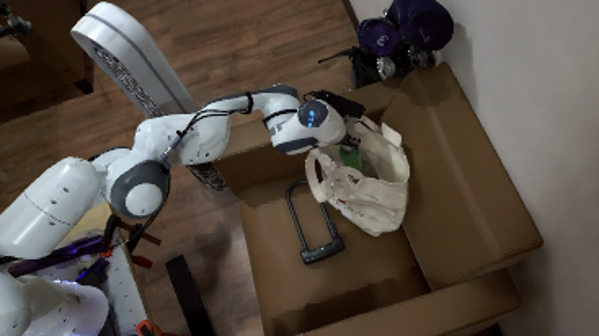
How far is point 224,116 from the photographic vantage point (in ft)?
3.511

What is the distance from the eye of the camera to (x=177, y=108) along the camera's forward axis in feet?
5.151

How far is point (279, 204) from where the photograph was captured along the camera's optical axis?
1.597m

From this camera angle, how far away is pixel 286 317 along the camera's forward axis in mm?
1436

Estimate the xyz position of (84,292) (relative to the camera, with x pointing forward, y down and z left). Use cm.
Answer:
(117.8, 29.6, 50.9)

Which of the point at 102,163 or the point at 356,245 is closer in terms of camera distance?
the point at 102,163

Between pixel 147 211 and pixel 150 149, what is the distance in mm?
125

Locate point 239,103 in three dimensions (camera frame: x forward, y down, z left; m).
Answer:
(1.119, -0.152, 0.140)

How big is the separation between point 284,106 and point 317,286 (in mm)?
596

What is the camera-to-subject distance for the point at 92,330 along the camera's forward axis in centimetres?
117.8

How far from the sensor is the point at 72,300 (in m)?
1.117

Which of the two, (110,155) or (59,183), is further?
(110,155)

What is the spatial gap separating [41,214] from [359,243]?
0.896 m

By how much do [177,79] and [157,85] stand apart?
8.3 centimetres

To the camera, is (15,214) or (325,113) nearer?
(15,214)

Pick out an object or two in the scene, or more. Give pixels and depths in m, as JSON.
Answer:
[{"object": "golf club head cover", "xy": [374, 35], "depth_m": 1.111}, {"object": "iron club", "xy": [415, 59], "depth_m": 1.289}]

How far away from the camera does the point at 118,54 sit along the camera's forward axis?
128.4cm

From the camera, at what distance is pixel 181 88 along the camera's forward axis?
1548 mm
